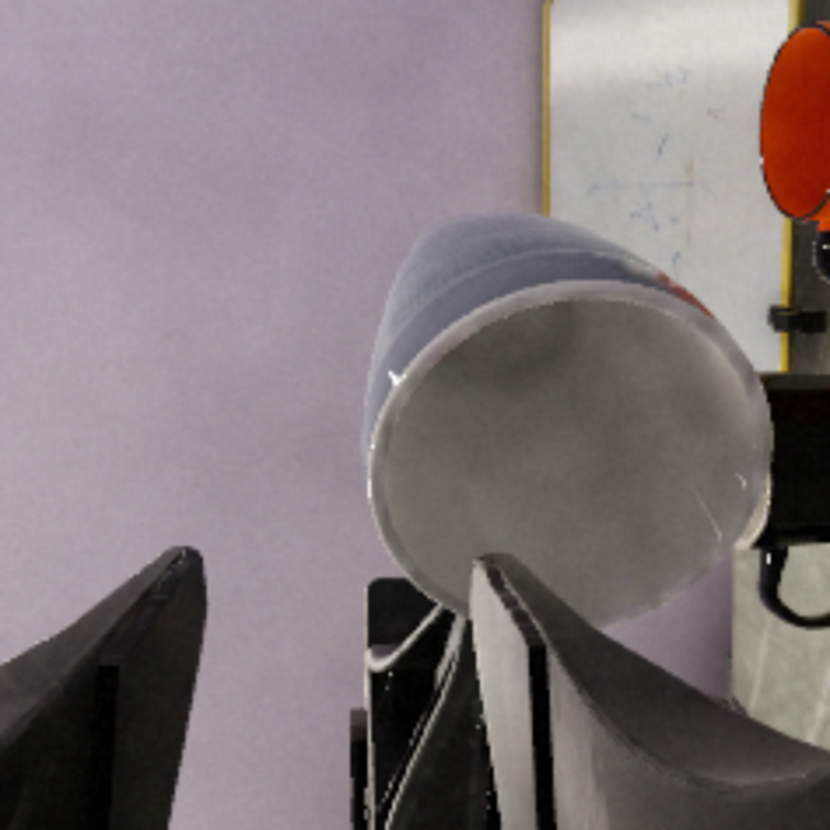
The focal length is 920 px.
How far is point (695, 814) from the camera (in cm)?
6.1
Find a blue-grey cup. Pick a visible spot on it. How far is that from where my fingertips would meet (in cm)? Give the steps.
Where the fingertips would meet: at (339, 541), depth ≈ 14.2 cm
Blue-grey cup: at (509, 369), depth ≈ 23.6 cm
Ahead = object depth - fingertip depth = 23.6 - 14.2 = 9.4 cm
Right of the fingertips ≈ 3.9 cm
Down from the fingertips ≈ -2.0 cm
Straight-line distance = √(ahead² + right² + down²) = √(9.4² + 3.9² + (-2.0)²) = 10.4 cm
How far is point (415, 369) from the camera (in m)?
0.146
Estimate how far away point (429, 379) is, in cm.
22.7
